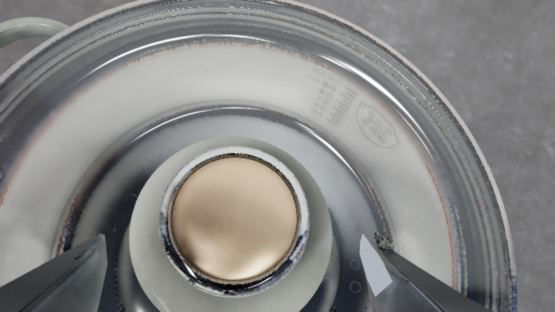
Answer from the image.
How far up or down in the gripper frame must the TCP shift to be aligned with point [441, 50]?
Up: 1.8 cm.

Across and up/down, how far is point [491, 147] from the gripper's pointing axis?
Right: 19.2 cm, then down: 4.9 cm.

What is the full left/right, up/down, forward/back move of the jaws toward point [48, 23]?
Left: 9.0 cm, then up: 5.3 cm, then forward: 12.5 cm.

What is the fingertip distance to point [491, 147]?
Approximately 29.3 cm.

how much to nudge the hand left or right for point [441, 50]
Right: 16.5 cm.

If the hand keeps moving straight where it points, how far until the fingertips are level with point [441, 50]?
Approximately 26.8 cm.

